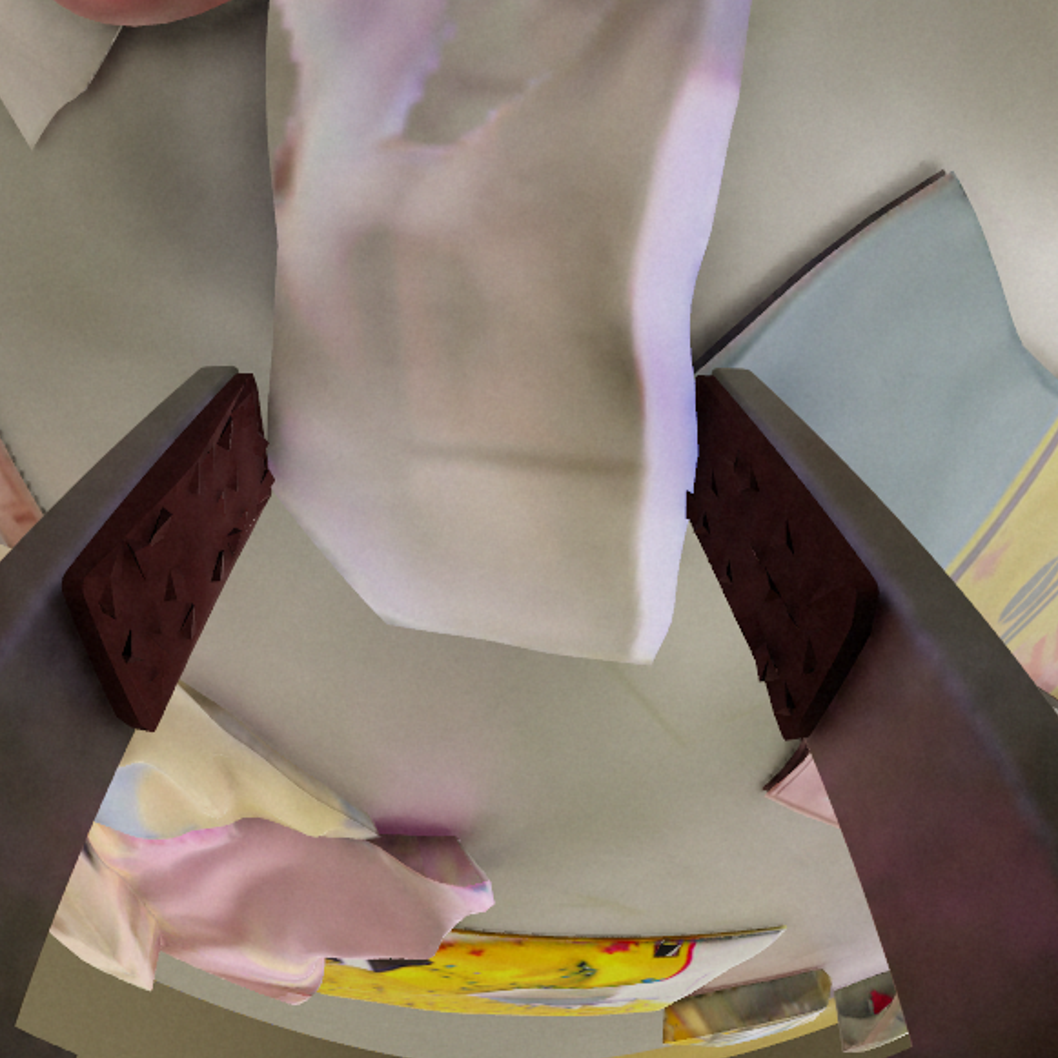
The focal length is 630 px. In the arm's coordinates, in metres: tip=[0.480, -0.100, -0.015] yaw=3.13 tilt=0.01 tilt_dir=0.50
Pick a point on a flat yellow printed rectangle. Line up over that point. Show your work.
Flat yellow printed rectangle: pixel (579, 975)
Where the gripper would land: (477, 351)
Gap right in the image ≈ 0.052 m
Gap up in the image ≈ -0.309 m
Image right, in the arm's axes = (cos(yaw), sin(yaw)) = (cos(3.13), sin(3.13)) = (-1.000, 0.012)
Image up, in the arm's axes = (-sin(yaw), cos(yaw)) = (-0.012, -1.000)
Move = gap right × image right + gap up × image up = 0.052 × (-1.000, 0.012) + (-0.309) × (-0.012, -1.000) = (-0.048, 0.310) m
Goal = tip + move = (0.480, -0.100) + (-0.048, 0.310) = (0.432, 0.210) m
Length of the move = √((-0.048)² + 0.310²) = 0.314 m
Lined up to begin with (within 0.02 m)? 0.314 ≥ 0.02, so no
